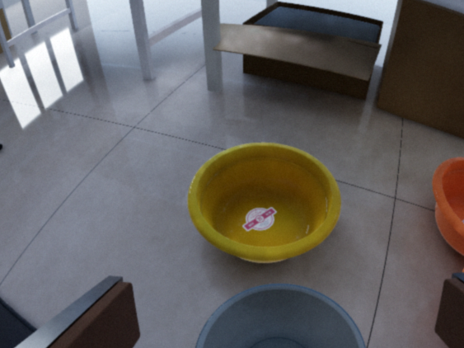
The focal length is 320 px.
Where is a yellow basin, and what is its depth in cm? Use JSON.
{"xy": [234, 193], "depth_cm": 75.4}
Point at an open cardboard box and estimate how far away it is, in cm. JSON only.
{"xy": [330, 65], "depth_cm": 87.6}
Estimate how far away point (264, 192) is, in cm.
77.3
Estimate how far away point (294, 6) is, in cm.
124.7
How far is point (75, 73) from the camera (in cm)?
124.0
